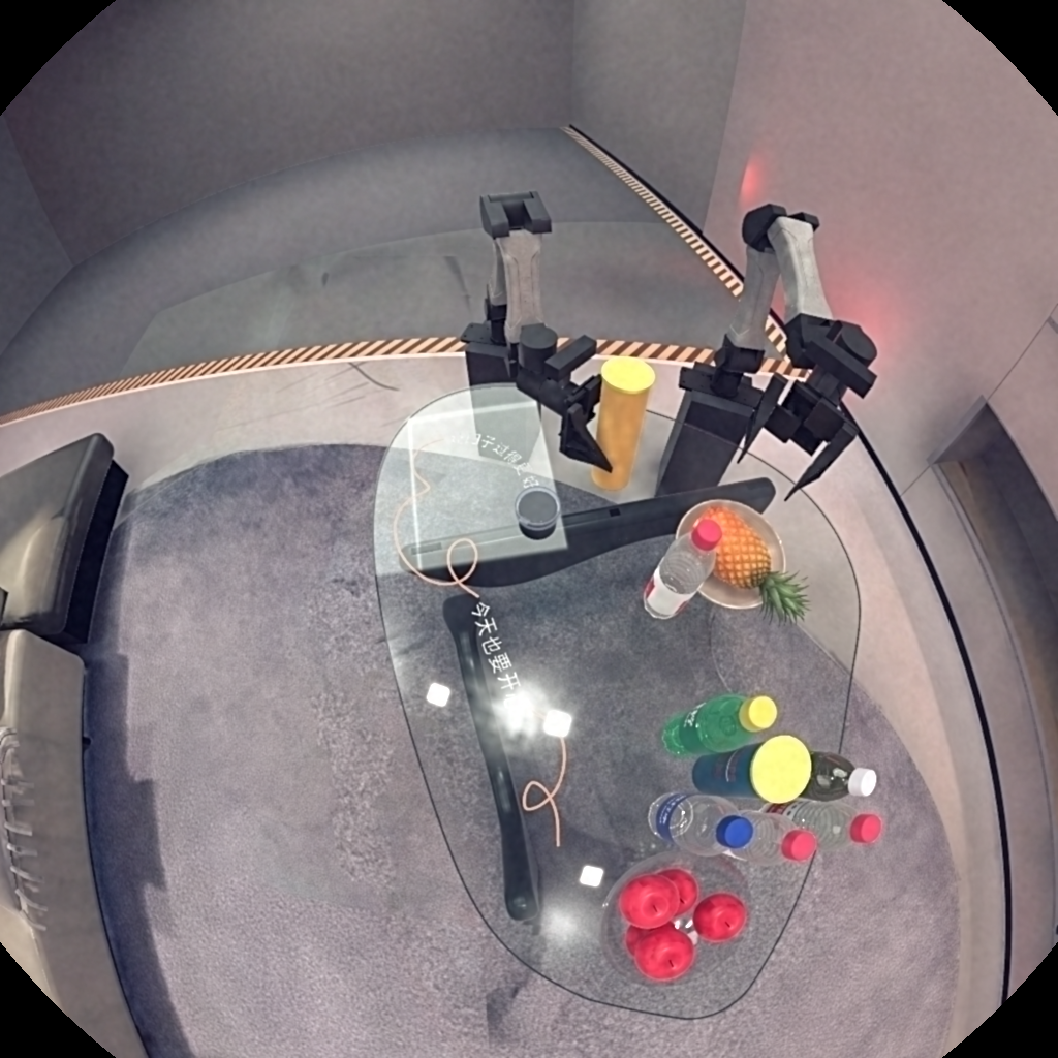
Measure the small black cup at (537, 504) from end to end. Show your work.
Real size ≈ 8.5 cm
Endpoints: (537, 485), (537, 540)
Apparent size = 540 - 485 = 55 px
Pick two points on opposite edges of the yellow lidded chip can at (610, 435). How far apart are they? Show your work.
Real size ≈ 6.3 cm
Endpoints: (596, 433), (638, 441)
Apparent size = √((638 - 596)² + (441 - 433)²) = 43 px
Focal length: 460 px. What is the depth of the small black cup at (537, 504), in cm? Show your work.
Depth = focal length · real size / apparent size = 460 · 8.5 / 55 = 71.1 cm
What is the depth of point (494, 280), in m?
0.797
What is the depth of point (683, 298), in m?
1.736
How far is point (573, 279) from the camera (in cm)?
178.7
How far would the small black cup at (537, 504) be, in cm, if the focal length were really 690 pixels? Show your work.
Depth = focal length · real size / apparent size = 690 · 8.5 / 55 = 106.6 cm
